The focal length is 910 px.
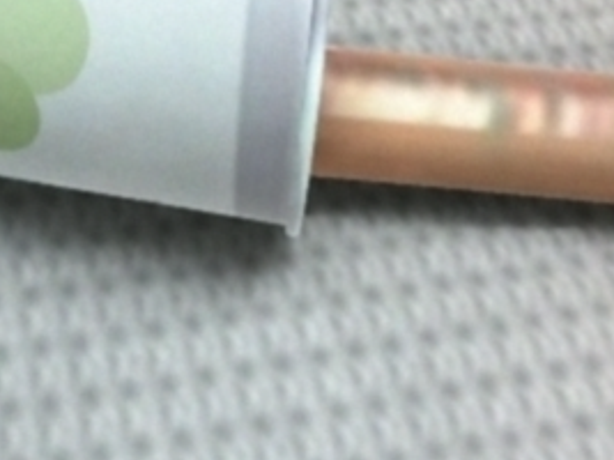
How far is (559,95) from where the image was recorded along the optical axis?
0.629ft

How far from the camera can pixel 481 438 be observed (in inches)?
7.17

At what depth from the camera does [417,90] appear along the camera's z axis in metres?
0.186

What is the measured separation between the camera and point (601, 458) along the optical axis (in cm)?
18.4

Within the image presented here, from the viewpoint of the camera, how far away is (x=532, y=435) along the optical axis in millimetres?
184

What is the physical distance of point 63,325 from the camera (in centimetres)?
17.9

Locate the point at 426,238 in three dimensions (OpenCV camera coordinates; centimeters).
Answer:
(2.6, 0.2, 20.4)

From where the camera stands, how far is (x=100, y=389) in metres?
0.174

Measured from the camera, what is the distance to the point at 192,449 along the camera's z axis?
171mm

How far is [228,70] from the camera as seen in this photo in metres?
0.148
